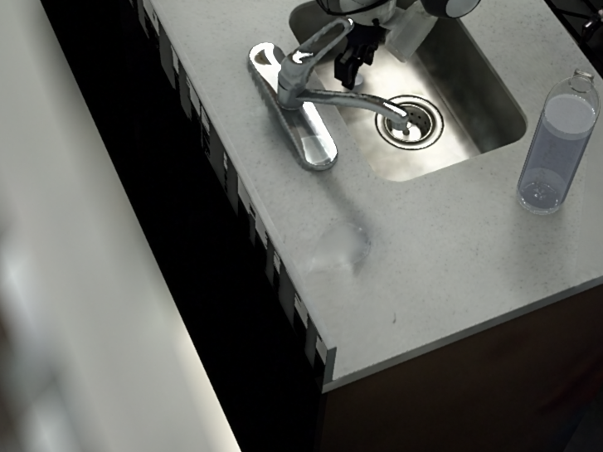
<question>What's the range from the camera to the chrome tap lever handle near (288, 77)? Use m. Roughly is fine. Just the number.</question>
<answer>1.8</answer>
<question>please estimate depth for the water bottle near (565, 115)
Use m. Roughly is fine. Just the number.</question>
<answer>1.6</answer>
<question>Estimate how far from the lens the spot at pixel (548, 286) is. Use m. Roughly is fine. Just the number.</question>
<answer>1.7</answer>
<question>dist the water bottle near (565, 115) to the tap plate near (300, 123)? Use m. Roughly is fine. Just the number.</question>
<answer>0.4</answer>
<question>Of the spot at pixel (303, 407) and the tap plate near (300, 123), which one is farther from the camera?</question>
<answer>spot at pixel (303, 407)</answer>
